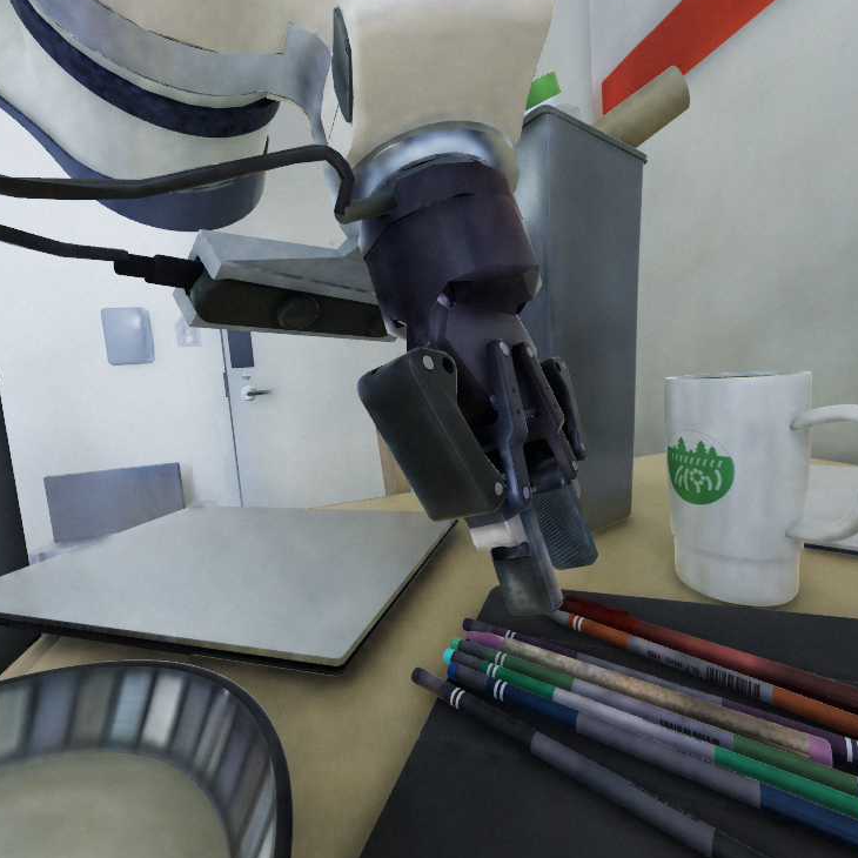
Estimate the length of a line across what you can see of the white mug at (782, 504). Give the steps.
Physical size ≈ 14.7 cm
Opposite edges: (782, 371), (782, 603)
Apparent size = 603 - 371 = 232 px
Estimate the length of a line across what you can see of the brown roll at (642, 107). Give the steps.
Physical size ≈ 4.3 cm
Opposite edges: (632, 94), (660, 130)
Apparent size = √((660 - 632)² + (130 - 94)²) = 46 px
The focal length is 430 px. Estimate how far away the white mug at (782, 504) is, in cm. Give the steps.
Depth = focal length · physical size / apparent size = 430 · 14.7 / 232 = 27.2 cm
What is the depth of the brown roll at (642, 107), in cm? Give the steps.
Depth = focal length · physical size / apparent size = 430 · 4.3 / 46 = 40.2 cm
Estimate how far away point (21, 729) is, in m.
0.154
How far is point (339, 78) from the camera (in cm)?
14.7
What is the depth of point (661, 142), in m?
0.842
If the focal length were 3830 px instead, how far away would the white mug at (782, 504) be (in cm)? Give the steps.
Depth = focal length · physical size / apparent size = 3830 · 14.7 / 232 = 242.7 cm
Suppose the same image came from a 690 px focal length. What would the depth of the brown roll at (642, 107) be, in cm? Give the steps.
Depth = focal length · physical size / apparent size = 690 · 4.3 / 46 = 64.5 cm
